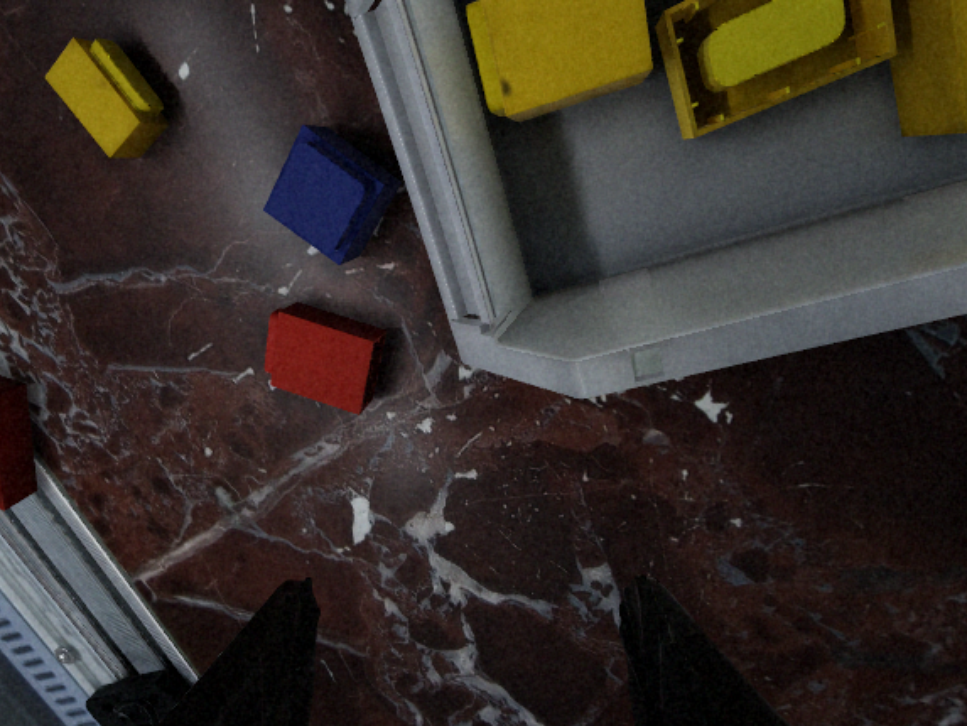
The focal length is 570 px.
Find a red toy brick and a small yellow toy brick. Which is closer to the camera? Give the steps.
Red toy brick: pixel (340, 375), depth ≈ 21.8 cm
Small yellow toy brick: pixel (108, 85), depth ≈ 19.1 cm
Compare the depths: 19.1 < 21.8
Closer: small yellow toy brick
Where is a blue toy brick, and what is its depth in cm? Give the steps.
Position in the image: (307, 201)
Endpoints: (298, 236), (359, 151)
Size in pixels = sqrt((359 - 298)^2 + (236 - 151)^2) = 105 px
Physical size ≈ 3.5 cm
Distance = focal length * physical size / size in pixels = 570 * 3.5 / 105 = 19.0 cm
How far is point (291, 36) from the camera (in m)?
0.19
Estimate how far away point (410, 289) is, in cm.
21.5
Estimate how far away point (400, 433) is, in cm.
24.1
